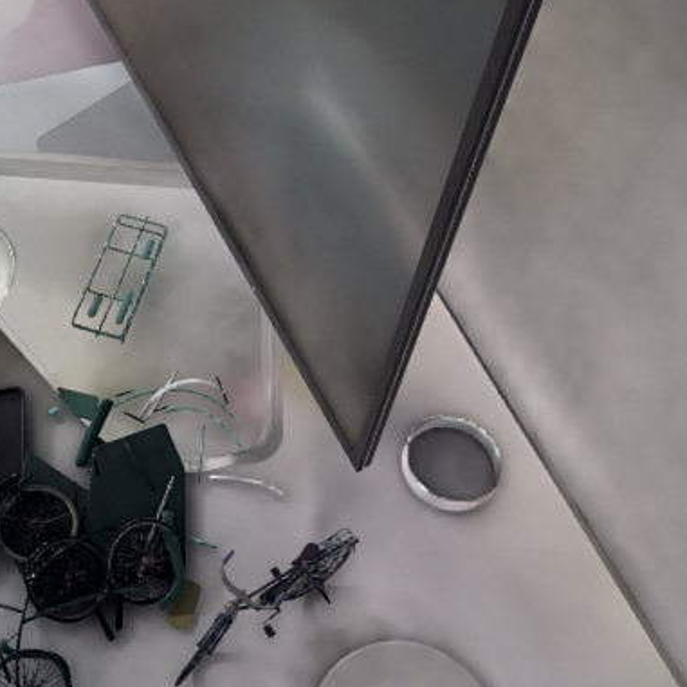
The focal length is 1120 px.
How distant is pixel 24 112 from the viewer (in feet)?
3.765

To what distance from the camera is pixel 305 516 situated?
0.940 meters

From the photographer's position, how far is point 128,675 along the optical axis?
0.840 meters

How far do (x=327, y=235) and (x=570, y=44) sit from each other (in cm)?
23.1

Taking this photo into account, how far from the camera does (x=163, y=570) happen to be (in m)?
0.878

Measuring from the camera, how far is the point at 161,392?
3.152ft

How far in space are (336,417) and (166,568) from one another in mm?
186

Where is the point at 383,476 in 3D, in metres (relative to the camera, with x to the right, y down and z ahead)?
(0.034, 0.115, 0.975)

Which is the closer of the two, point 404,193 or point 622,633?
point 404,193

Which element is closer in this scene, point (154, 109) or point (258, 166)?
point (258, 166)

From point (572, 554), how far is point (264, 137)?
1.438ft

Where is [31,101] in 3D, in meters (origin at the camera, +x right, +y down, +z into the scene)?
(-0.327, -0.253, 1.158)

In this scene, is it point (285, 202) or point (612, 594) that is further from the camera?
point (612, 594)

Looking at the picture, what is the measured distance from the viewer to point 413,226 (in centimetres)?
65.7

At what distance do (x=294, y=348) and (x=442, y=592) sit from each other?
233 mm

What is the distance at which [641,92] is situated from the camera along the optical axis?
2.520 feet

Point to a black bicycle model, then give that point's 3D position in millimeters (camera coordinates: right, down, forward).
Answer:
(311, 549), at (-24, 150, 821)

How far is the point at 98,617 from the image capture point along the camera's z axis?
0.855 meters
